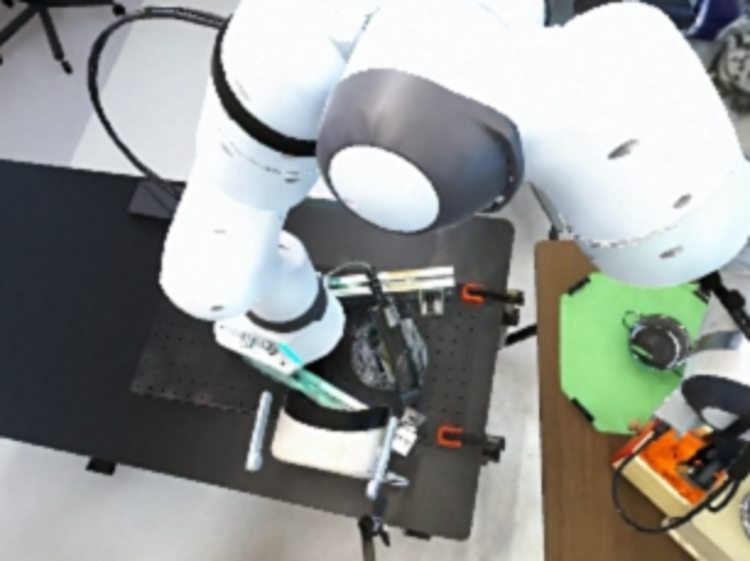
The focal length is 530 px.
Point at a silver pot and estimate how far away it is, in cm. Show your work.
Position in the image: (677, 344)
Opposite edges: (649, 369), (661, 314)
Size in the image = sqrt((661 - 649)^2 + (369 - 314)^2) = 56 px
Actual size: about 9.8 cm
Distance = focal length * actual size / size in the image = 530 * 9.8 / 56 = 92.8 cm
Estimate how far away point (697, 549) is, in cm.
79.4
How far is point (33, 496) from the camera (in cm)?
169.3
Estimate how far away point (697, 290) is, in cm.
93.9
